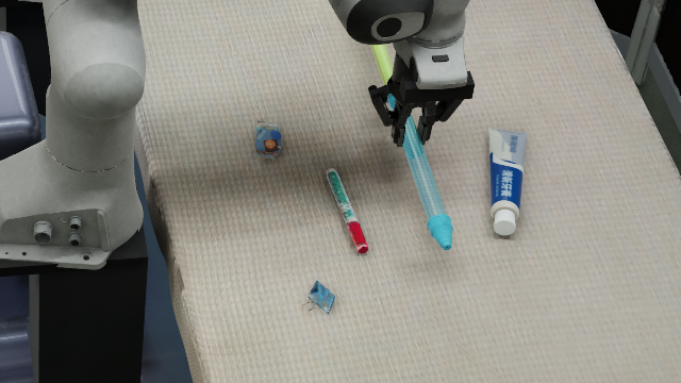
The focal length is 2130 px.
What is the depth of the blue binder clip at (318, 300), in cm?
294.9
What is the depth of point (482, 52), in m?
3.074
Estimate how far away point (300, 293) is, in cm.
273.2
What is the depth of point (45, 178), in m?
2.662
